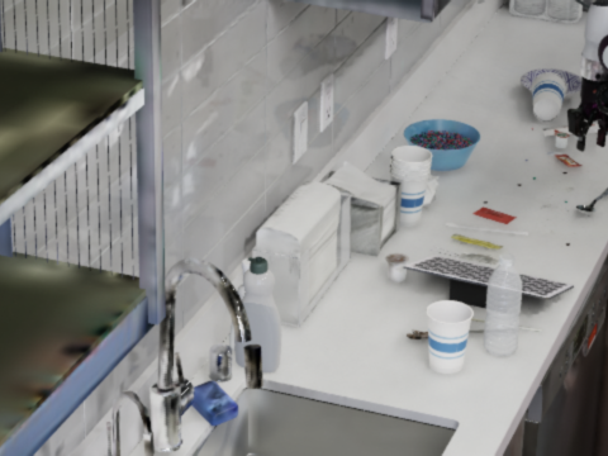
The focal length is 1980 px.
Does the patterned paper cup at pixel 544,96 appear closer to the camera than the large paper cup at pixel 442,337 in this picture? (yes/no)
no

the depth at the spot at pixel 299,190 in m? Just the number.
3.93

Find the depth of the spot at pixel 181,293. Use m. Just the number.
3.56

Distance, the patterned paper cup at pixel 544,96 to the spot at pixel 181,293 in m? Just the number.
1.47

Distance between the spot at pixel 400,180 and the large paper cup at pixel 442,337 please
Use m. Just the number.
0.61

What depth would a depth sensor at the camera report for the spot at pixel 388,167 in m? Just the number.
4.49

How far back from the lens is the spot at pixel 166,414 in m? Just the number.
3.38

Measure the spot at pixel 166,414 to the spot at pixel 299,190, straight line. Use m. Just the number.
0.71

